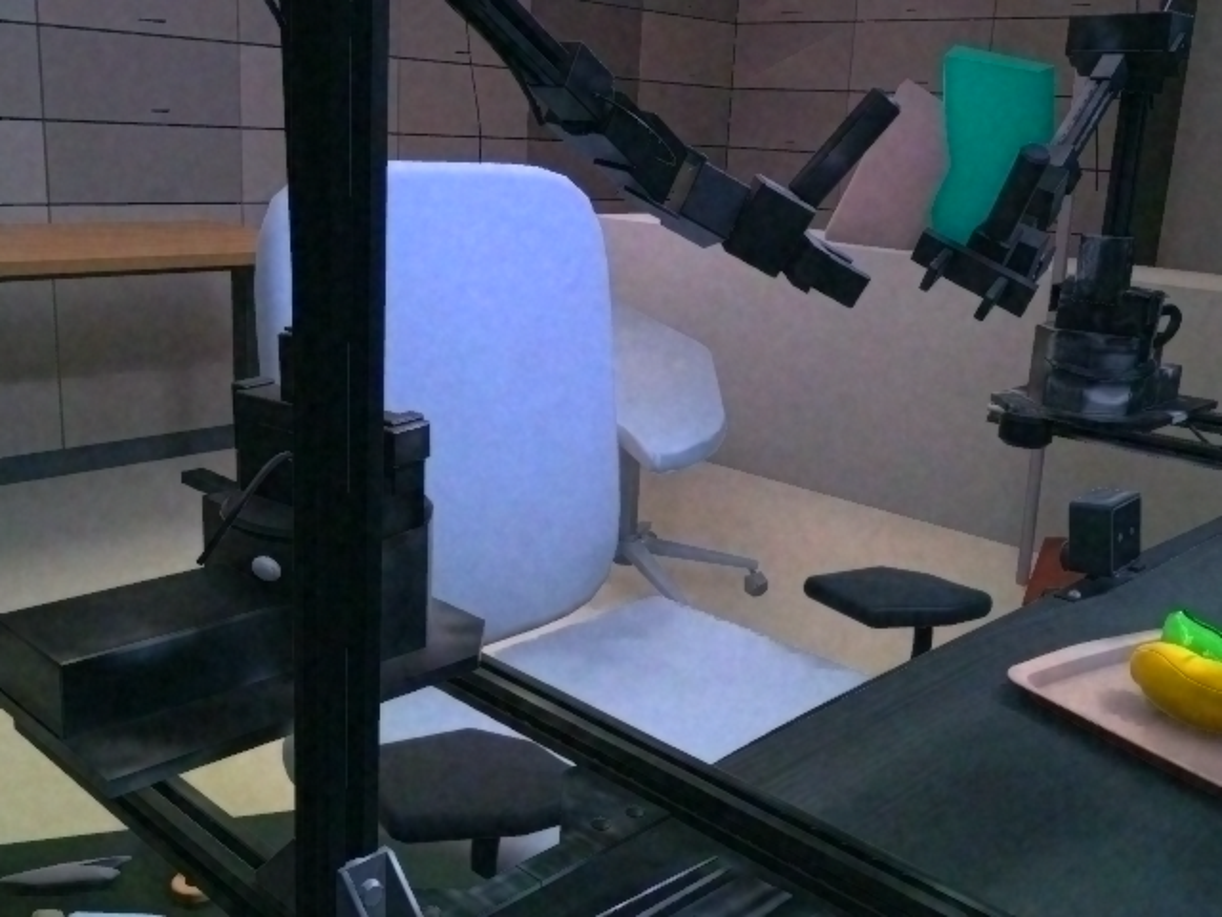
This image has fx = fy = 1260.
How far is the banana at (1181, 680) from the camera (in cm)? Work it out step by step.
Physical span ≈ 3.4 cm
Edges: (1168, 714), (1193, 652)
Apparent span = √((1193 − 1168)² + (714 − 652)²) = 67 px
Distance from the camera = focal length × physical span / apparent span = 1260 × 3.4 / 67 = 63.9 cm
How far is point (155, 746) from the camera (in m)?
0.519
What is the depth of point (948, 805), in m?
0.558
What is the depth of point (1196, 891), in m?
0.503
